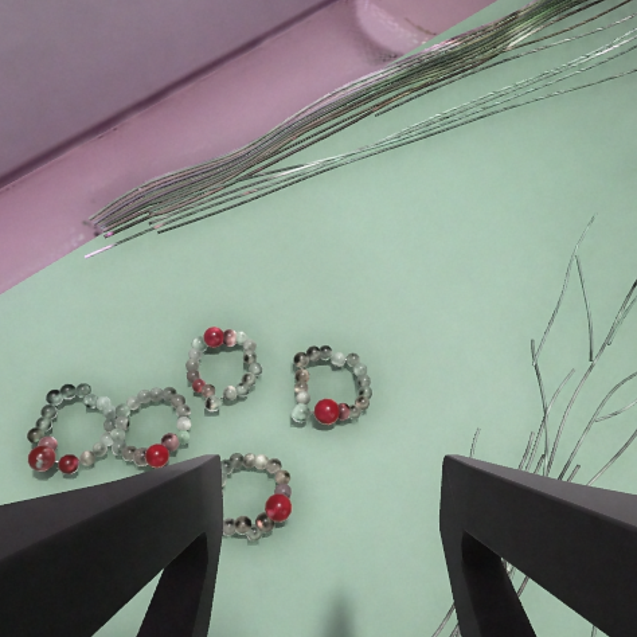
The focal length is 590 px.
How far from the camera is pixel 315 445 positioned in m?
0.184

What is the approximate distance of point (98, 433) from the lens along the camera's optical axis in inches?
7.35

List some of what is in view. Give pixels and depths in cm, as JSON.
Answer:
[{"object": "beaded ring", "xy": [280, 497], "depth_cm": 16.9}]

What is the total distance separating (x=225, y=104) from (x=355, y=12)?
77mm

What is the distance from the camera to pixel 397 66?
0.813 ft

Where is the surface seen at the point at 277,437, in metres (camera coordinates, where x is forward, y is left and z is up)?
(0.185, 0.013, -0.038)

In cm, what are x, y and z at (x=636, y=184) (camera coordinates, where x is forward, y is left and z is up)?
(22.4, -12.1, 5.1)

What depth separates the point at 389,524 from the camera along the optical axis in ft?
0.569

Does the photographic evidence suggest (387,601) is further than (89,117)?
No

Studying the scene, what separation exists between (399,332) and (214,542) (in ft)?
0.394

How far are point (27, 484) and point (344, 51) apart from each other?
21.0cm

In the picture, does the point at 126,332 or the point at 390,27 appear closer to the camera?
the point at 126,332

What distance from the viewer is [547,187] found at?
0.736 feet

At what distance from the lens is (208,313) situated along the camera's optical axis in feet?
0.669

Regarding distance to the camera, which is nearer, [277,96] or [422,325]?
[422,325]

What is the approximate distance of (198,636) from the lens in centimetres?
8.1

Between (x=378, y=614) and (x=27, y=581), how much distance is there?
14.7 centimetres

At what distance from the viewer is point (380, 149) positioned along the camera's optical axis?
231mm
